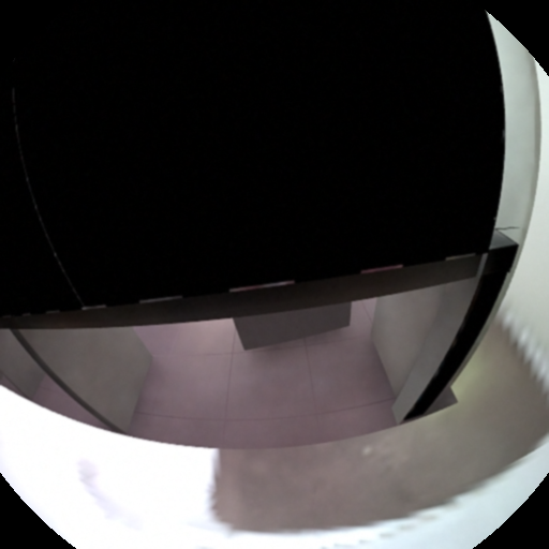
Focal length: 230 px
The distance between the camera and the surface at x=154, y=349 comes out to 1302mm.
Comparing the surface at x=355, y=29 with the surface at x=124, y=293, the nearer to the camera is the surface at x=355, y=29.
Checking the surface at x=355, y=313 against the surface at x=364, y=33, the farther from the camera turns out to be the surface at x=355, y=313.
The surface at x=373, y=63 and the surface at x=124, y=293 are 467mm apart.
